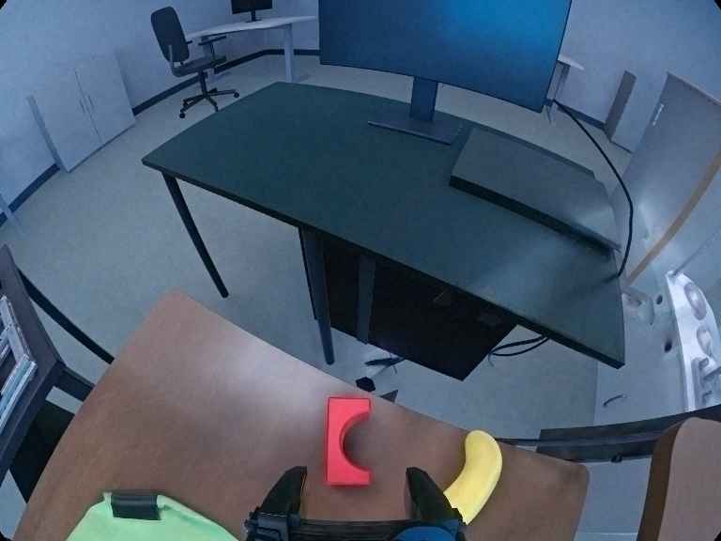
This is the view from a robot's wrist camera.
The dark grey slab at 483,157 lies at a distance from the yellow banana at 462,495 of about 59 centimetres.
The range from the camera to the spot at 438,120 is 71 centimetres.
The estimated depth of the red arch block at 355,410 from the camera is 19 centimetres.
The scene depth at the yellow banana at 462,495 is 15 centimetres.
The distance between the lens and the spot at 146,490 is 16 centimetres.
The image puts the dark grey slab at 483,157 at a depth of 57 centimetres.
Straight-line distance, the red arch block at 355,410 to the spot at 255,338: 11 centimetres.
